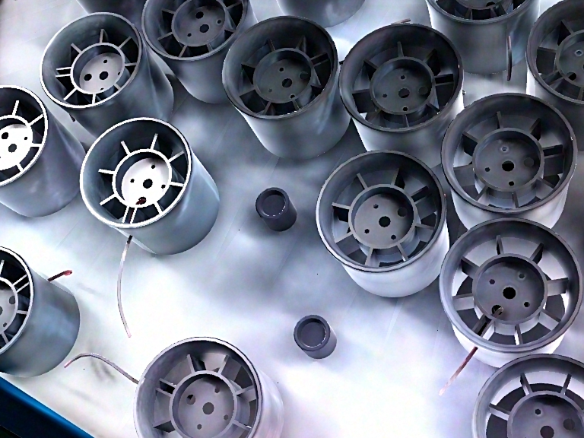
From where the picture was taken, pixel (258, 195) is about 42 cm away.
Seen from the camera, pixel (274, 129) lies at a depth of 41 cm.
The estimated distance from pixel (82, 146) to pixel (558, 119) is 25 cm.
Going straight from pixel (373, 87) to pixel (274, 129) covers 5 cm.
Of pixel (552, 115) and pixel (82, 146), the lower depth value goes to pixel (552, 115).
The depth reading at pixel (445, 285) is 35 cm.
